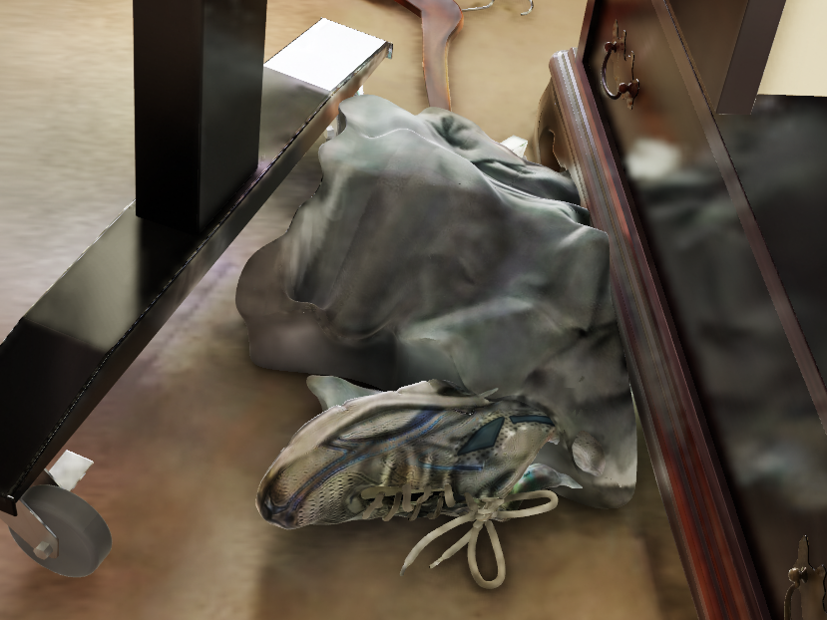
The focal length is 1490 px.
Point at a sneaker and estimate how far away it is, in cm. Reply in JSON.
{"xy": [351, 471], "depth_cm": 108.1}
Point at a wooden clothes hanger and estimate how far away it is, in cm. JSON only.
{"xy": [437, 34], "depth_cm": 163.9}
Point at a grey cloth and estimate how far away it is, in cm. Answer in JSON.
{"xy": [525, 271], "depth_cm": 118.1}
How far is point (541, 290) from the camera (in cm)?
117.4
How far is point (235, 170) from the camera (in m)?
1.20
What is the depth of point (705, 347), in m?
1.09
